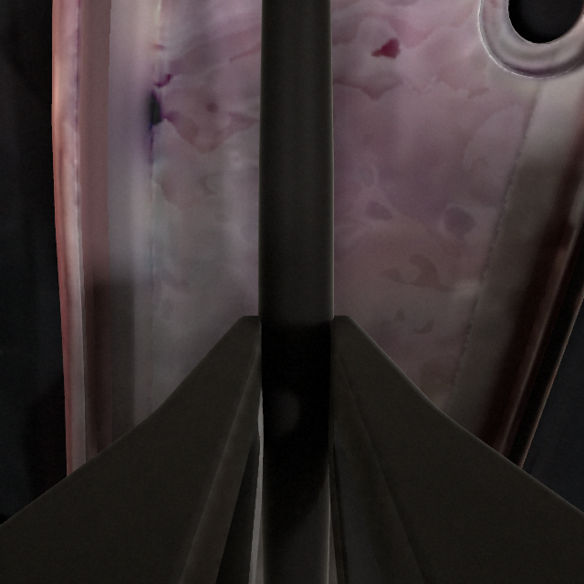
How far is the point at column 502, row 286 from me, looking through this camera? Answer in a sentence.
Measured from the camera, the point at column 502, row 286 is 0.109 m away.
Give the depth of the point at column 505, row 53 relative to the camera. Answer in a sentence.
The camera depth at the point at column 505, row 53 is 0.095 m.
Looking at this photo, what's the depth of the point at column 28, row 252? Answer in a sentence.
From where the picture was taken, the point at column 28, row 252 is about 0.110 m away.
